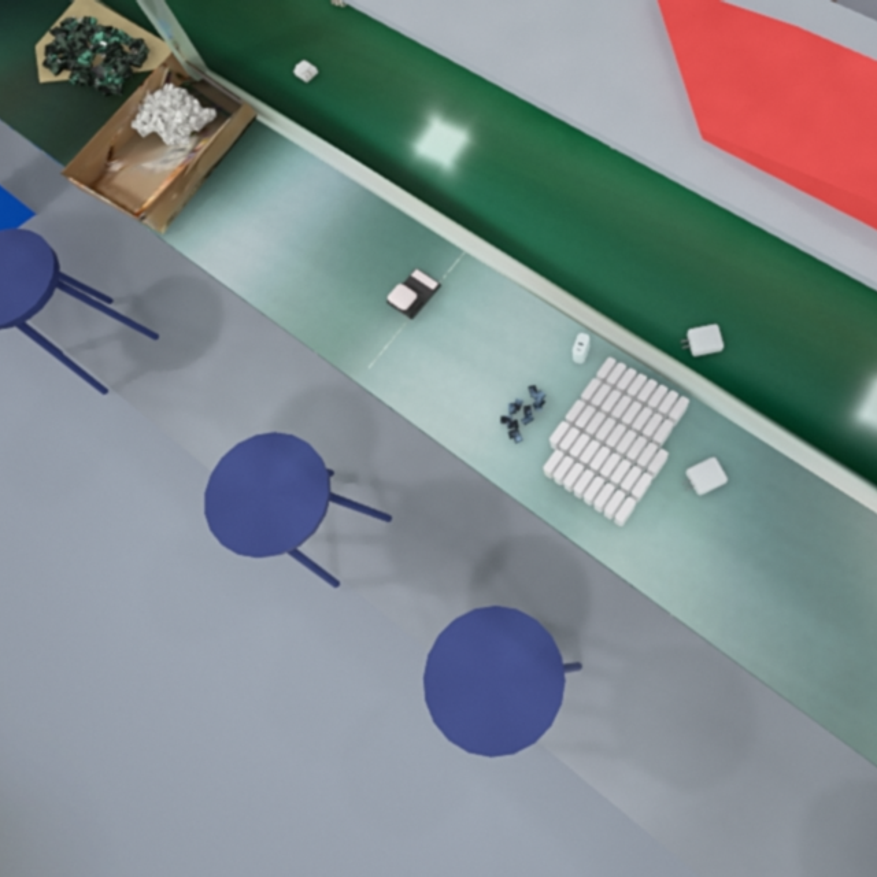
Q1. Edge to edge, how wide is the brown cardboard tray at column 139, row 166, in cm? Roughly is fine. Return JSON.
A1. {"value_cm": 27}

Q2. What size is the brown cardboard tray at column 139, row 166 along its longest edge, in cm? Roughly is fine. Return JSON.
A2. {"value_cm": 40}

